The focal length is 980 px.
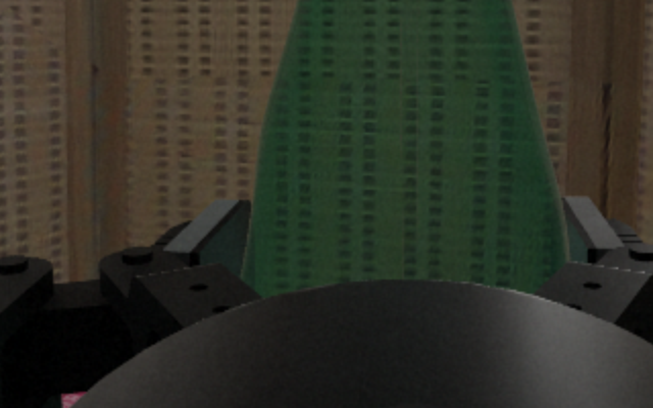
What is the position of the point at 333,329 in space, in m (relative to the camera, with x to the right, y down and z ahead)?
(0.001, 0.008, 0.067)

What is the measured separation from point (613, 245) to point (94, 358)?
8.6cm

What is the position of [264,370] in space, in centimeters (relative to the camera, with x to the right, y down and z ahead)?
(-0.4, 1.0, 6.3)

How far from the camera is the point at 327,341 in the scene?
0.065 meters

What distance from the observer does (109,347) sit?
158 millimetres

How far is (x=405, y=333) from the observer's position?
65mm

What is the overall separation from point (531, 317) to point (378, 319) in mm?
11

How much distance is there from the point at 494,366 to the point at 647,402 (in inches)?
0.40

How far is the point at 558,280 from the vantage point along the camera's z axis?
13.2 centimetres

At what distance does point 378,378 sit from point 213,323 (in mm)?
20

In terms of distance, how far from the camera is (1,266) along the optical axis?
155mm

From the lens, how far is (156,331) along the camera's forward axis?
13.2 cm

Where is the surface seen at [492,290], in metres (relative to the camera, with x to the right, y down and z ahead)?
(0.012, 0.007, 0.074)

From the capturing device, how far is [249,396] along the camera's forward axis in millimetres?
59

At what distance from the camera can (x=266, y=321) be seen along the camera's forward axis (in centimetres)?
7.1

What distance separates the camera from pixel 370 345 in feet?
0.207
